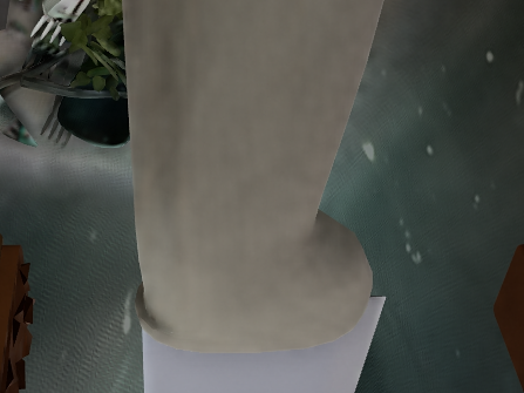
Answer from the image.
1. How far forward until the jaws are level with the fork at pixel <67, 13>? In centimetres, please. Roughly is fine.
About 37 centimetres.
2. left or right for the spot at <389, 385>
It's right for the spot at <389, 385>.
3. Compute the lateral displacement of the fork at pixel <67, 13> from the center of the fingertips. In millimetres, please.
It's 62 millimetres left.
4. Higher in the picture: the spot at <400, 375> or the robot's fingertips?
The robot's fingertips are higher in the picture.
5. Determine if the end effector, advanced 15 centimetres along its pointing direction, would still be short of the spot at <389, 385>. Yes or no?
yes
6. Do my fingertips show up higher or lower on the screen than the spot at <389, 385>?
In the camera image, the fingertips appear higher than the spot at <389, 385>.
